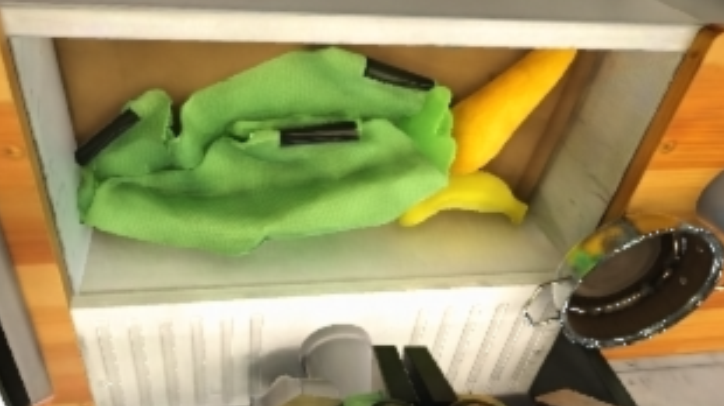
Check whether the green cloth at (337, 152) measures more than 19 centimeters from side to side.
No
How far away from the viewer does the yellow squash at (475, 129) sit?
Estimated at 33.8 centimeters.
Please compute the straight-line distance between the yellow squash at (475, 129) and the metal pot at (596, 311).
It comes to 15.7 centimeters.
